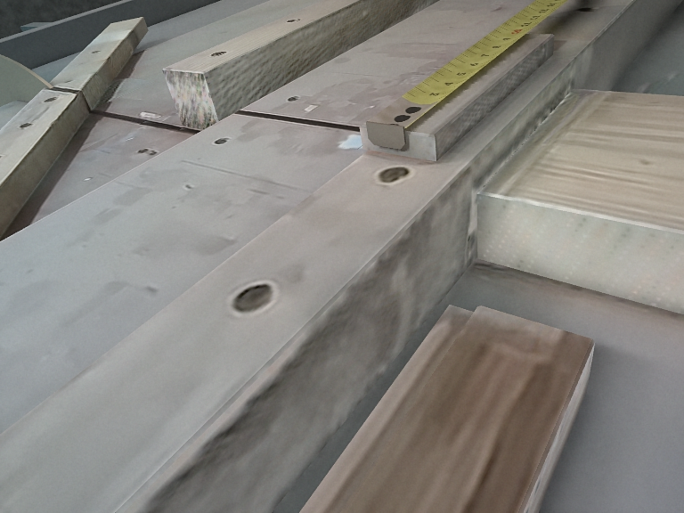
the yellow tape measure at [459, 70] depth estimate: 196 millimetres
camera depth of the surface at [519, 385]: 114 millimetres
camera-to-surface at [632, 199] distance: 148 millimetres
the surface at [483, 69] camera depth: 196 millimetres
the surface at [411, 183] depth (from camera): 154 millimetres
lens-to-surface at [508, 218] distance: 163 millimetres
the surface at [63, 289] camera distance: 176 millimetres
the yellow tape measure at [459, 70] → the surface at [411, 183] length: 68 millimetres
